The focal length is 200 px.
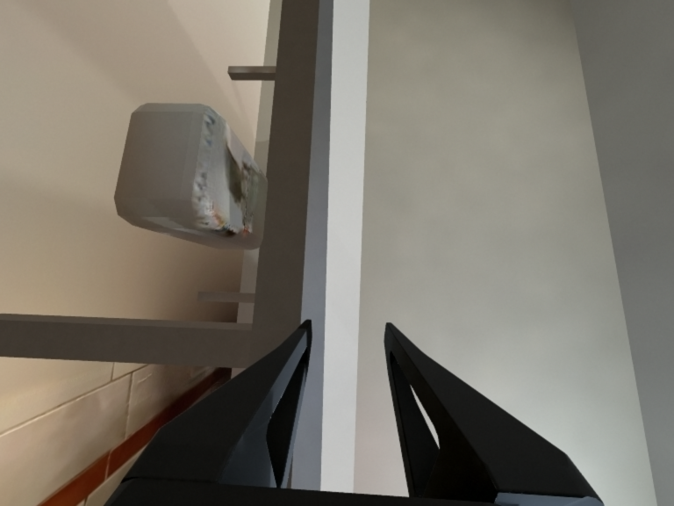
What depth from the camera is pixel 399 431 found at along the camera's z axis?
0.086 meters

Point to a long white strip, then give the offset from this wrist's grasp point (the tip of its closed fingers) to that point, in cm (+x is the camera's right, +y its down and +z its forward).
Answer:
(340, 227), offset (-0.5, -5.6, -2.0)

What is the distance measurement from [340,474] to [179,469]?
101 mm

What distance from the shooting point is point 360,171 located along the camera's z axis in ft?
0.312

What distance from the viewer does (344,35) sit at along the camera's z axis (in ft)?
0.304

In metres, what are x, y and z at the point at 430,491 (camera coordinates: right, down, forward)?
(0.027, 0.070, 0.059)

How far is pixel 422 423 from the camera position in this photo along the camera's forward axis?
0.273 feet

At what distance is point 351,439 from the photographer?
0.330ft

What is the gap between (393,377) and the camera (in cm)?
9.6

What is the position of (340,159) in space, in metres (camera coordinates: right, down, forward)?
(0.001, -0.044, 0.095)

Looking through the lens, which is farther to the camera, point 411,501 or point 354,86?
point 354,86

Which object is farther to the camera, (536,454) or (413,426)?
(413,426)

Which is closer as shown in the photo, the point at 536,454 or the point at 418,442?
the point at 536,454

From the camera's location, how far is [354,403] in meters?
0.100

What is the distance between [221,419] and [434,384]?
0.058 m

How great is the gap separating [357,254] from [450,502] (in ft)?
0.249

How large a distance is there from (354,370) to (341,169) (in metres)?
0.097

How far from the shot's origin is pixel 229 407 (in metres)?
0.050
